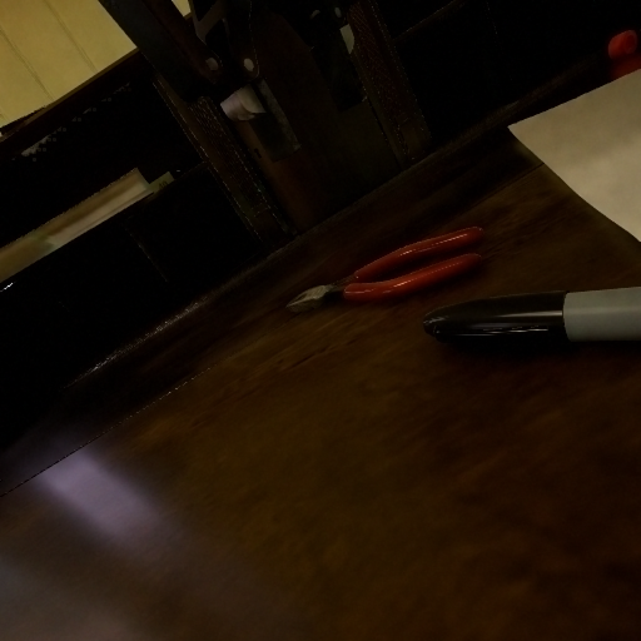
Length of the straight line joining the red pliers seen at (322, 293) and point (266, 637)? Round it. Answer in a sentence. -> As the crow flies, the red pliers seen at (322, 293) to point (266, 637) is 18 cm.
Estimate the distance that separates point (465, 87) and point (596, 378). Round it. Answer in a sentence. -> The distance from point (465, 87) to point (596, 378) is 57 cm.
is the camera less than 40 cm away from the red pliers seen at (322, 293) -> yes
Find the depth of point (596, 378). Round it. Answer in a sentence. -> From the lens, point (596, 378) is about 11 cm away.
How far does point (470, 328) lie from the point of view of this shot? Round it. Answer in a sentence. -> The camera sees point (470, 328) at a depth of 14 cm.
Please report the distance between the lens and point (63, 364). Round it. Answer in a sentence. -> Along the camera's viewing axis, point (63, 364) is 59 cm out.
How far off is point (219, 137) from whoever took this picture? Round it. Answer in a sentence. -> Seen from the camera, point (219, 137) lies at a depth of 44 cm.
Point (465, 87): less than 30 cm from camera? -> no
